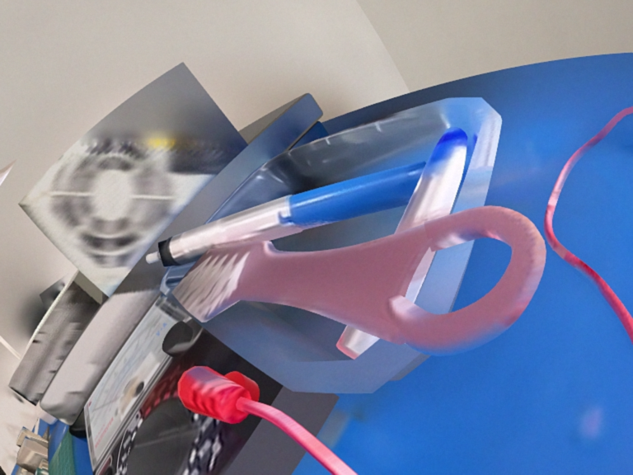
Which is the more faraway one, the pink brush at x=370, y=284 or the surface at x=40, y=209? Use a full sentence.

Measured from the camera, the farther of the pink brush at x=370, y=284 and the surface at x=40, y=209 is the surface at x=40, y=209.

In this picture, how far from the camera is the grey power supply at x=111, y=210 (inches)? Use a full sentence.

Relative to the camera, the grey power supply at x=111, y=210 sits at a depth of 6.0 inches.

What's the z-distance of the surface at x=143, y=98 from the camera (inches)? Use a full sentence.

The surface at x=143, y=98 appears at a camera distance of 6.3 inches.

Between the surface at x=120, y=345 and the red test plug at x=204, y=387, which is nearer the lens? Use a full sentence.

Depth-wise, of the red test plug at x=204, y=387 and the surface at x=120, y=345, the nearer is the red test plug at x=204, y=387.

